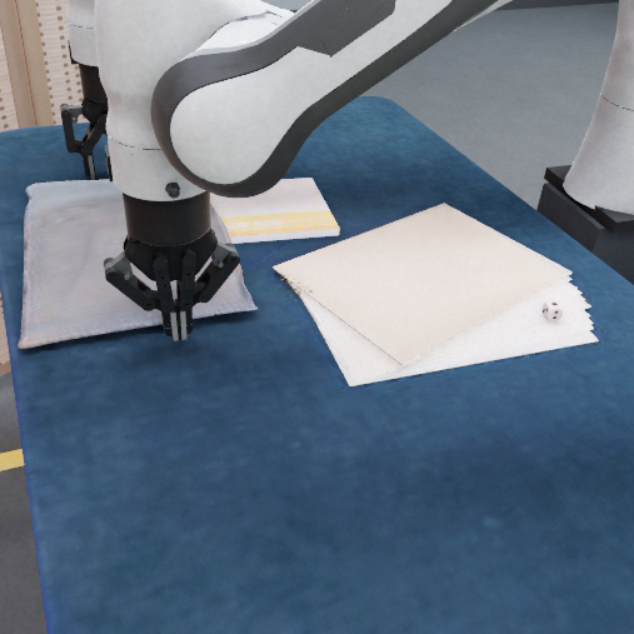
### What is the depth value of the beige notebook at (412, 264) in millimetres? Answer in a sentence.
The beige notebook at (412, 264) sits about 886 mm away.

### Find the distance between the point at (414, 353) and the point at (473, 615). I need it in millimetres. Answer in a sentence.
I get 283 mm.

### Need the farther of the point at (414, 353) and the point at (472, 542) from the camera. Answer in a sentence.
The point at (414, 353) lies farther out.

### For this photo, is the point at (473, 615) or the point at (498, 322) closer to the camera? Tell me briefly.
Closer: the point at (473, 615)

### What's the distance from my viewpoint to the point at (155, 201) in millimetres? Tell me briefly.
About 612 mm from the camera.

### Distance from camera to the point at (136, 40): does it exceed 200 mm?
yes

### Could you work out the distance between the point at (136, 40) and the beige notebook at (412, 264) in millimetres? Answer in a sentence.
It's about 454 mm.

